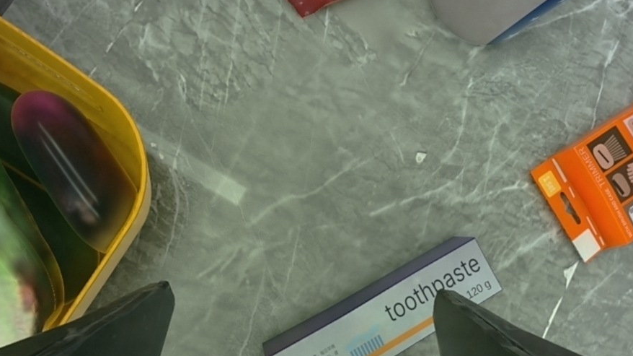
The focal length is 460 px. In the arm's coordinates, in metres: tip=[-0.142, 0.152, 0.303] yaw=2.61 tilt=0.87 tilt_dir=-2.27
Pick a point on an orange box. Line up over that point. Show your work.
Orange box: pixel (613, 192)
Spot straight below the gripper: (255, 251)
Offset right in the picture ≈ 0.315 m
Offset up in the picture ≈ 0.054 m
Picture right, in the arm's axes = (cos(yaw), sin(yaw)) = (cos(2.61), sin(2.61)) = (-0.862, 0.507)
Picture up, in the arm's axes = (-sin(yaw), cos(yaw)) = (-0.507, -0.862)
Move = offset right × picture right + offset up × picture up = 0.315 × (-0.862, 0.507) + 0.054 × (-0.507, -0.862) = (-0.299, 0.113) m
Goal = tip + move = (-0.142, 0.152) + (-0.299, 0.113) = (-0.441, 0.265) m
Distance to move = √((-0.299)² + 0.113²) = 0.320 m
Lined up before moving (within 0.02 m)? 0.320 ≥ 0.02, so no
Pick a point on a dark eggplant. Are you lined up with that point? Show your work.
Dark eggplant: pixel (84, 196)
Spot straight below the gripper: (255, 251)
Offset right in the picture ≈ -0.104 m
Offset up in the picture ≈ 0.035 m
Picture right, in the arm's axes = (cos(yaw), sin(yaw)) = (cos(2.61), sin(2.61)) = (-0.862, 0.507)
Picture up, in the arm's axes = (-sin(yaw), cos(yaw)) = (-0.507, -0.862)
Move = offset right × picture right + offset up × picture up = -0.104 × (-0.862, 0.507) + 0.035 × (-0.507, -0.862) = (0.072, -0.083) m
Goal = tip + move = (-0.142, 0.152) + (0.072, -0.083) = (-0.070, 0.069) m
Distance to move = √(0.072² + (-0.083)²) = 0.110 m
Lined up (within 0.02 m)? 0.110 ≥ 0.02, so no
